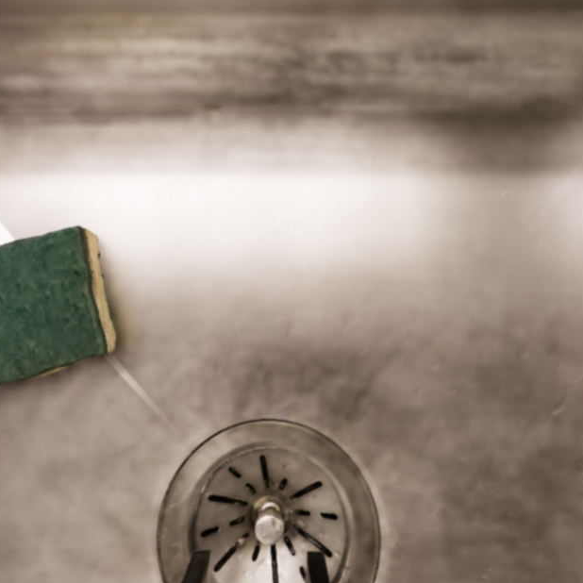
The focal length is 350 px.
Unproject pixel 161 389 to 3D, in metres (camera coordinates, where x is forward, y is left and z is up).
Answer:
(0.190, 0.071, -0.053)

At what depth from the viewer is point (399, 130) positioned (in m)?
0.207

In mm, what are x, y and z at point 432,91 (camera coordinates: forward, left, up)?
(208, -83, 120)

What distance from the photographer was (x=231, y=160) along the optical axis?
0.203 metres

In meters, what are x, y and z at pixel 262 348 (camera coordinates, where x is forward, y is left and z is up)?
(0.193, 0.016, -0.031)

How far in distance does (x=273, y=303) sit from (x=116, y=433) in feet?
0.358

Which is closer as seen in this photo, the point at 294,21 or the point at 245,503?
the point at 294,21

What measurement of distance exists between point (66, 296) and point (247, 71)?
0.528 feet

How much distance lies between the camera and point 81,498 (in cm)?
18.1

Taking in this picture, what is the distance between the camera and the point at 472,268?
0.656 ft

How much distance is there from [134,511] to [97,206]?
169 mm

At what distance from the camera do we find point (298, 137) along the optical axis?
0.674ft

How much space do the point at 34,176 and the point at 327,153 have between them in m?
0.174

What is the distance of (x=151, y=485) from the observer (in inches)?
7.26

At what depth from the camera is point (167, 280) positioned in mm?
195

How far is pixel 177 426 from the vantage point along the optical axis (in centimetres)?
18.8

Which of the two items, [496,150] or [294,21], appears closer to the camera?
[294,21]

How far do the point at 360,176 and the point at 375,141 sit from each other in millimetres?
24

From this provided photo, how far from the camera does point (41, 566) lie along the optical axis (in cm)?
17.6

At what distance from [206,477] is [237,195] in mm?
158
